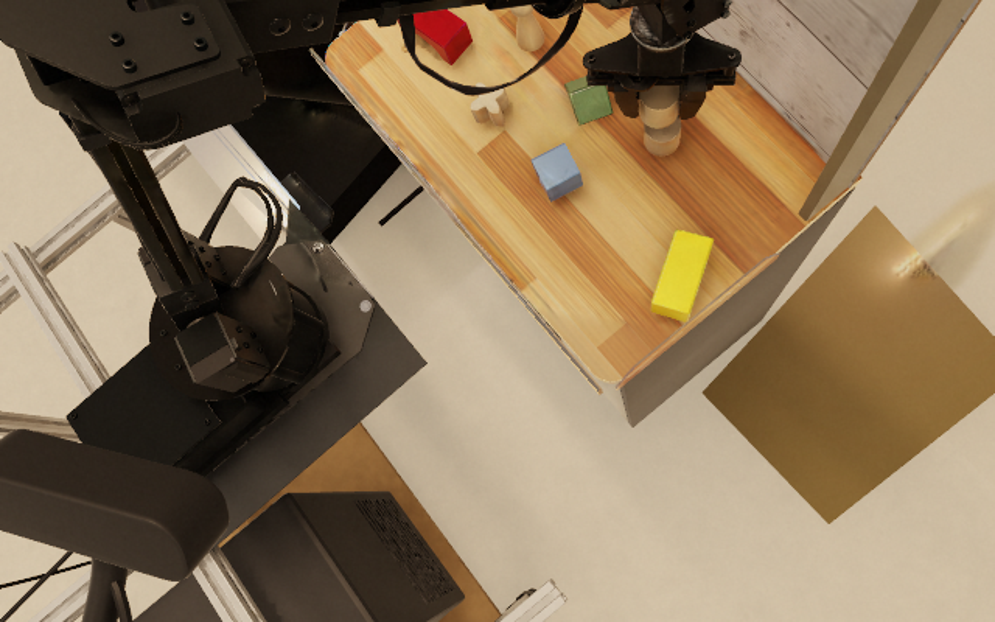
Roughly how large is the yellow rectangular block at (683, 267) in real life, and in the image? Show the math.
Physical size ≈ 6.5 cm
Edge pixels: (667, 316), (695, 233)
Apparent size = √((695 - 667)² + (316 - 233)²) = 88 px
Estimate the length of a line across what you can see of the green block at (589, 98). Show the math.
Physical size ≈ 3.7 cm
Edge pixels: (582, 77), (597, 119)
Apparent size = √((597 - 582)² + (119 - 77)²) = 45 px
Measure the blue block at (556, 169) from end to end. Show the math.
Physical size ≈ 3.7 cm
Edge pixels: (547, 151), (568, 192)
Apparent size = √((568 - 547)² + (192 - 151)²) = 46 px
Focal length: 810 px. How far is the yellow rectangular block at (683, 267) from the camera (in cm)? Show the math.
Depth = focal length × physical size / apparent size = 810 × 6.5 / 88 = 59.8 cm
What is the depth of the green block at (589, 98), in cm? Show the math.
Depth = focal length × physical size / apparent size = 810 × 3.7 / 45 = 66.6 cm
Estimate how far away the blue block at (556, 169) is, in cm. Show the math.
Depth = focal length × physical size / apparent size = 810 × 3.7 / 46 = 65.2 cm
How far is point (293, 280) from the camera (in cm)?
65.1
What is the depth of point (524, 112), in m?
0.675
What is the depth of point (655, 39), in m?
0.487
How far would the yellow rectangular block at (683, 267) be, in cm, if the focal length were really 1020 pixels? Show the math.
Depth = focal length × physical size / apparent size = 1020 × 6.5 / 88 = 75.3 cm
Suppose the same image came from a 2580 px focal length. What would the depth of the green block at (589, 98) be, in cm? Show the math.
Depth = focal length × physical size / apparent size = 2580 × 3.7 / 45 = 212.1 cm
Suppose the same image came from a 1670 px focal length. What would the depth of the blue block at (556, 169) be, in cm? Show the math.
Depth = focal length × physical size / apparent size = 1670 × 3.7 / 46 = 134.3 cm
